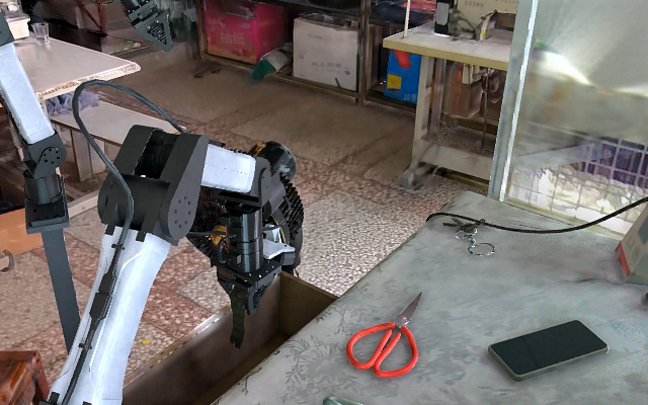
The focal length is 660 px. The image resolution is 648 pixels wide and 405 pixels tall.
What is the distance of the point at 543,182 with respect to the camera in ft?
4.77

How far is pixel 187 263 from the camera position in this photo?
9.009 feet

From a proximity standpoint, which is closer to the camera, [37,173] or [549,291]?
[549,291]

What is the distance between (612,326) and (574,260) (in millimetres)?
190

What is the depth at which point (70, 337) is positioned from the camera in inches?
60.25

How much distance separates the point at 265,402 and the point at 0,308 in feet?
6.26

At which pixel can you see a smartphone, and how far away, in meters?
(578,338), 1.031 meters

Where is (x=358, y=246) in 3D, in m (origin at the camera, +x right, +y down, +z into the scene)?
(0.151, 0.191, 2.870)

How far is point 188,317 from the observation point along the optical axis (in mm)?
2435

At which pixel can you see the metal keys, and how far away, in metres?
(470, 229), 1.318 metres

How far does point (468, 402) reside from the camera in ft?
3.04

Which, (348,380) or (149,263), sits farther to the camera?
(348,380)

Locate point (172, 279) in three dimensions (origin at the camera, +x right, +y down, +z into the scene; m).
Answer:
(-0.603, 0.309, 2.643)

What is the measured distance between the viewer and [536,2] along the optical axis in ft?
4.28

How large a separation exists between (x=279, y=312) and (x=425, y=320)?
385 mm

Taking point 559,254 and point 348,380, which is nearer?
point 348,380

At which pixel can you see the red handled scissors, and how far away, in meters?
(411, 308), 1.095 meters

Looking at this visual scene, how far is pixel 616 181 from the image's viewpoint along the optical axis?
135.7 centimetres

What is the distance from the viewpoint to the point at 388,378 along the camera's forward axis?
38.04 inches

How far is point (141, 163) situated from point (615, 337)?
0.78 meters
